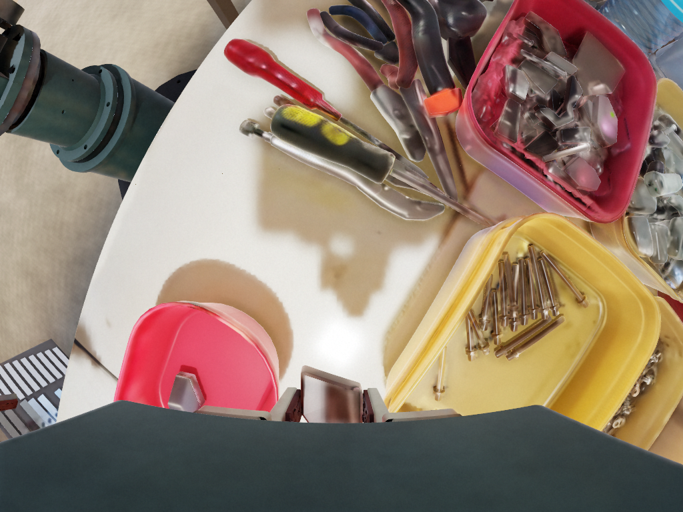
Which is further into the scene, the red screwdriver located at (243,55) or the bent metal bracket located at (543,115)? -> red screwdriver
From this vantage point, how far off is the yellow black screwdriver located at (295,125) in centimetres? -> 23.3
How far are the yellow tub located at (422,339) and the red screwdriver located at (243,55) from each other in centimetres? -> 27.5
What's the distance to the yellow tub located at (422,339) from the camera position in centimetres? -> 22.8
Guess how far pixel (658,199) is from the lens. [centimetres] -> 22.9
